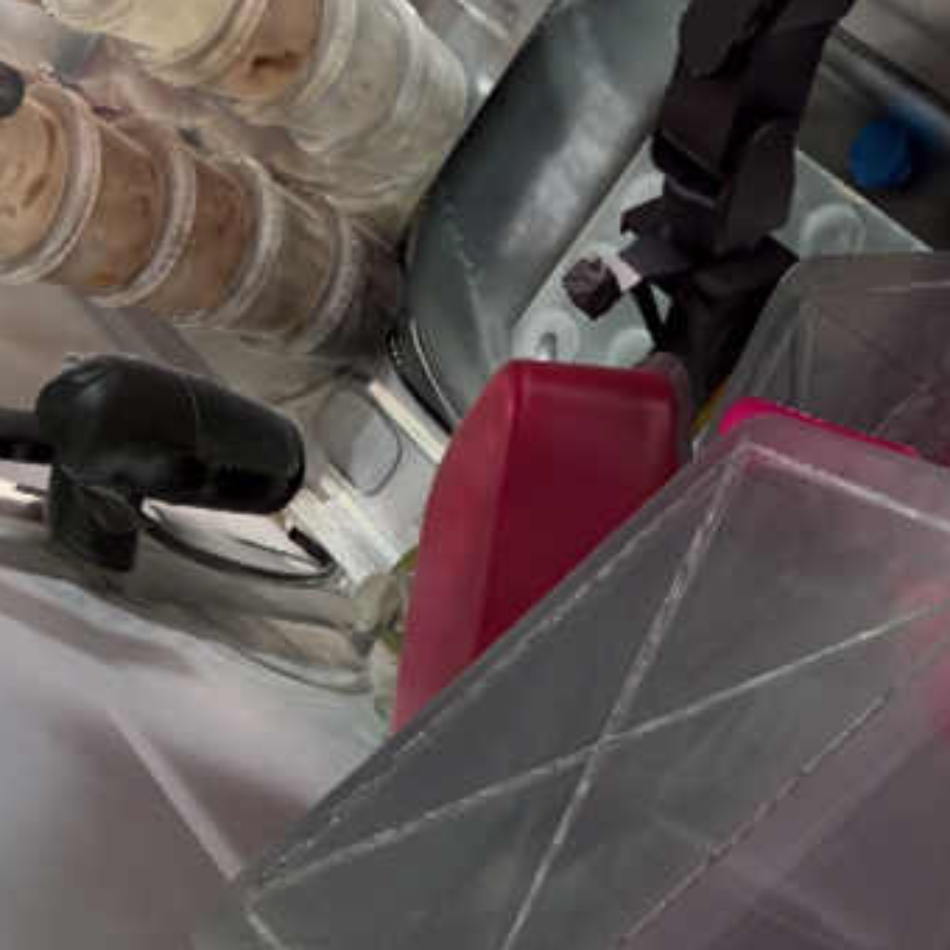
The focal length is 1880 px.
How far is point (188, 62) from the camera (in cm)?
116.2
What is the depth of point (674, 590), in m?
0.644
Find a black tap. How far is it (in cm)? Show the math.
Location: (138, 420)
Opposite edges: (47, 488), (262, 402)
Apparent size = √((262 − 47)² + (488 − 402)²) = 232 px
Real size ≈ 13.4 cm
Depth = focal length × real size ÷ apparent size = 1880 × 13.4 ÷ 232 = 108.6 cm
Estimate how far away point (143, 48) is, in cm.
119.3
